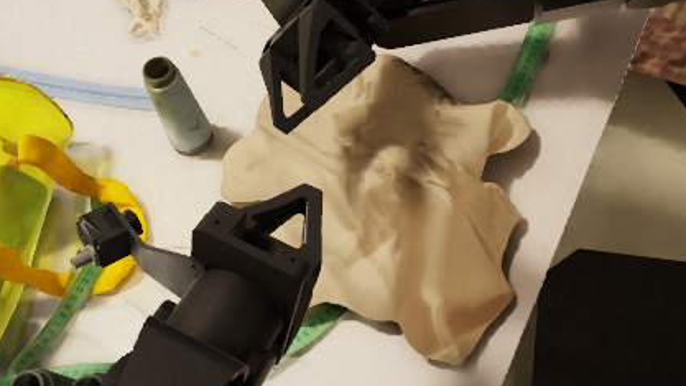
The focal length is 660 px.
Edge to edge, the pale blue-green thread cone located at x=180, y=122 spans 0.041 m.
